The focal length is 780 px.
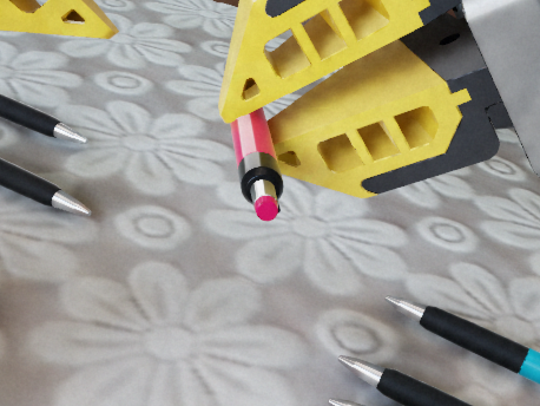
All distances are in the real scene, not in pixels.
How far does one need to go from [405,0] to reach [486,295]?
17.0 centimetres

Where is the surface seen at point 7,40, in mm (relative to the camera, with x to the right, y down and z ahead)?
(-151, -93, 454)

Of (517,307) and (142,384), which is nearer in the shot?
(142,384)

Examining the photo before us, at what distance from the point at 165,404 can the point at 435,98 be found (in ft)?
0.391

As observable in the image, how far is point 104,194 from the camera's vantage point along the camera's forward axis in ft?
1.088

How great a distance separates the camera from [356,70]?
23.8 cm

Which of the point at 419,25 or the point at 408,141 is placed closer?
the point at 419,25

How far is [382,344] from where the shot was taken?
281 mm

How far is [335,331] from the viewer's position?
0.927 ft

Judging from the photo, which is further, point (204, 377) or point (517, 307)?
point (517, 307)

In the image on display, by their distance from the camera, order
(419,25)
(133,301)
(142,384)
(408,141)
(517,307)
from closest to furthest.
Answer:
(419,25) → (408,141) → (142,384) → (133,301) → (517,307)

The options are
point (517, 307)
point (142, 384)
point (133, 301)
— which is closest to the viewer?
point (142, 384)

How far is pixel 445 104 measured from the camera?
20.2 cm

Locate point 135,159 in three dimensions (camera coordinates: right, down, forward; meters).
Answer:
(-0.062, -0.020, 0.362)

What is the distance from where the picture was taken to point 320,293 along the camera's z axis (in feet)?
0.989

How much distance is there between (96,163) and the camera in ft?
1.154

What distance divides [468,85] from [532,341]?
14.3 centimetres

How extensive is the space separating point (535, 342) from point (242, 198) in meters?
0.138

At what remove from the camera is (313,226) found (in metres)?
0.343

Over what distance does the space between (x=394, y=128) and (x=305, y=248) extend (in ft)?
0.411

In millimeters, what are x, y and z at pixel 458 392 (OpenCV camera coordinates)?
(65, 66, 267)

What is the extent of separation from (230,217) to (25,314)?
0.106m

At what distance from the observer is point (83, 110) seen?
1.297 ft
